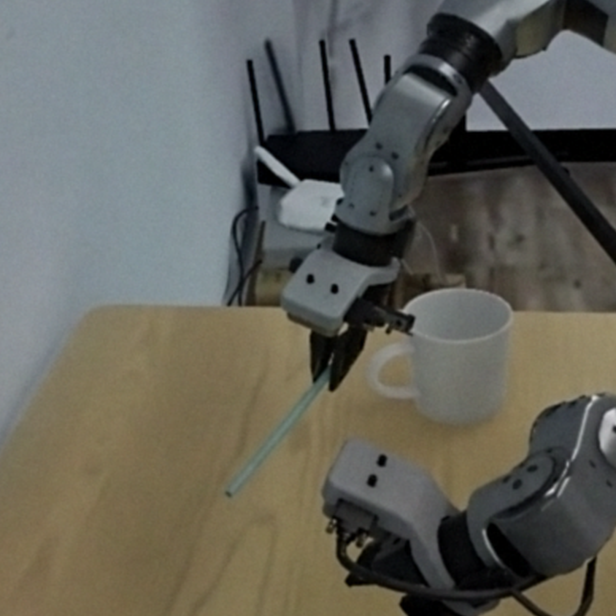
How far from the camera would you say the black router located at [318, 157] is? About 255 cm
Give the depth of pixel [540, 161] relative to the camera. About 260 cm
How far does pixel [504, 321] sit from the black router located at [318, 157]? About 138 cm
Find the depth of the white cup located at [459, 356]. About 116 cm
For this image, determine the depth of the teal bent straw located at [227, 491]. About 99 cm
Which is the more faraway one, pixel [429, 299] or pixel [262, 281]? Pixel [262, 281]
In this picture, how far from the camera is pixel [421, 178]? About 102 cm
